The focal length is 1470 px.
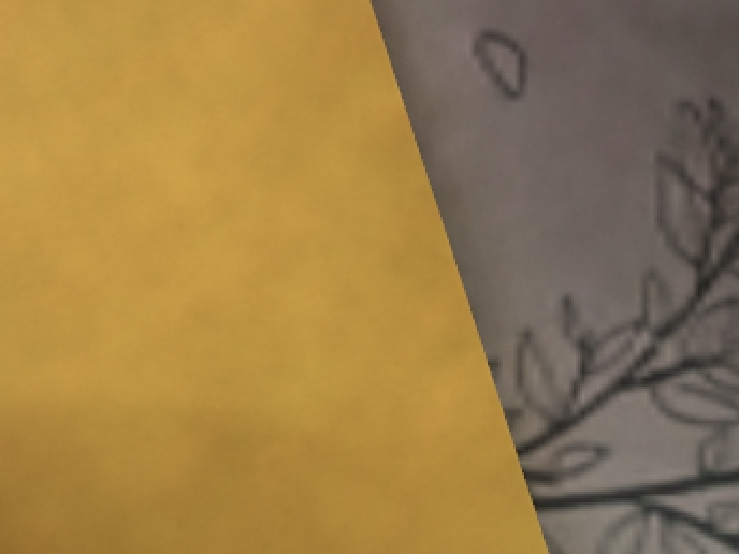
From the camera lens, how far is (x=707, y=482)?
0.105 meters

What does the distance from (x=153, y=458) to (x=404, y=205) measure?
24mm

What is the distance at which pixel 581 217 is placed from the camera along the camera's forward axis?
0.107 m

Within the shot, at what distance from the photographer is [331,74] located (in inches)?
4.03

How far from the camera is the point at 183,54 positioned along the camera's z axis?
0.102 m

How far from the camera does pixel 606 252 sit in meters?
0.106

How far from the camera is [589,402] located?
0.105m

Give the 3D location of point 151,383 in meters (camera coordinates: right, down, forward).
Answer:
(-0.015, 0.007, 0.100)

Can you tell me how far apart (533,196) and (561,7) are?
1.4 cm

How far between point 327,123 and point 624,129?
0.073 feet

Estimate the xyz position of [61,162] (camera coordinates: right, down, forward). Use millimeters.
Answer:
(-21, -8, 100)

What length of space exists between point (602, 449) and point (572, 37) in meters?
0.030

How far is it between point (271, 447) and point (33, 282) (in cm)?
2.0

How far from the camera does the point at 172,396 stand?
0.100 metres

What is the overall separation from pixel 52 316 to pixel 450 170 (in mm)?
30

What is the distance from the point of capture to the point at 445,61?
4.22 inches

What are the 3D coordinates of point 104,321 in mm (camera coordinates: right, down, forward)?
(-18, 3, 100)

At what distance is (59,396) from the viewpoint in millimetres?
99
